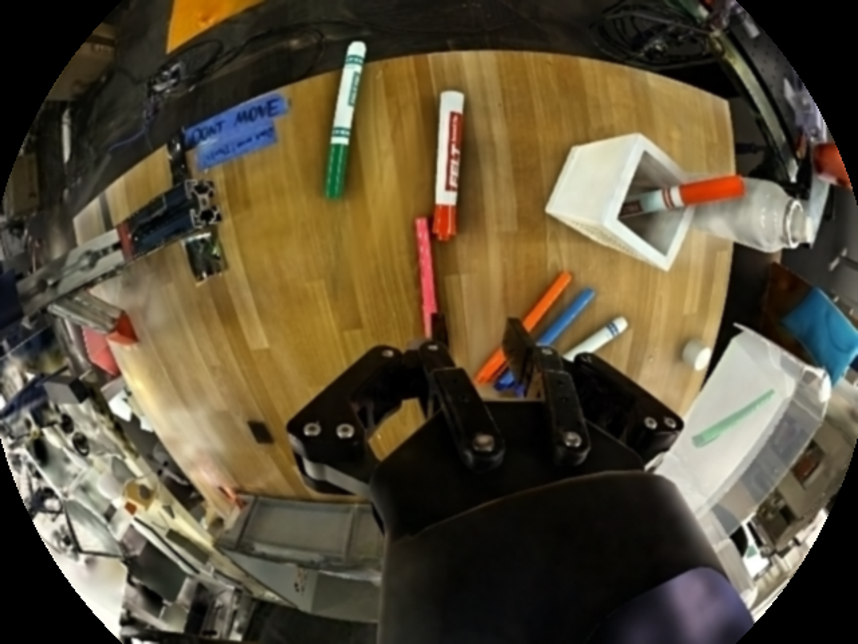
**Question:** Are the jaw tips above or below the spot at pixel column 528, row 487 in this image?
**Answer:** Above

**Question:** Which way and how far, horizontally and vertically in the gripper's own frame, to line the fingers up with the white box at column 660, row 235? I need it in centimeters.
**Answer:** Right: 14.0 cm and up: 6.1 cm

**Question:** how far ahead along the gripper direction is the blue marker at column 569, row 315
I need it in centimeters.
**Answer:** 8.9 cm

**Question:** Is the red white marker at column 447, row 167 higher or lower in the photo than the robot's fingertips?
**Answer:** Higher

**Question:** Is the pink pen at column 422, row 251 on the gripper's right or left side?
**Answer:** Left

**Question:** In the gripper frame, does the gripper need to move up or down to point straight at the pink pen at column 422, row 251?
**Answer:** Up

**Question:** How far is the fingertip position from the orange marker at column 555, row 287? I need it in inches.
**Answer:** 5.0 in

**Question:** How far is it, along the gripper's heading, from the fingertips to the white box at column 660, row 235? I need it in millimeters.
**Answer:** 23 mm

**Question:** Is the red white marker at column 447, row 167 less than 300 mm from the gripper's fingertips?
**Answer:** Yes

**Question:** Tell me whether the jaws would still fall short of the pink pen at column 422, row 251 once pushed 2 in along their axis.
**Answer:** Yes

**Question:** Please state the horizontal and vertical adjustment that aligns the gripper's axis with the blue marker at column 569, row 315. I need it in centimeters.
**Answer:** Right: 10.9 cm and down: 3.3 cm

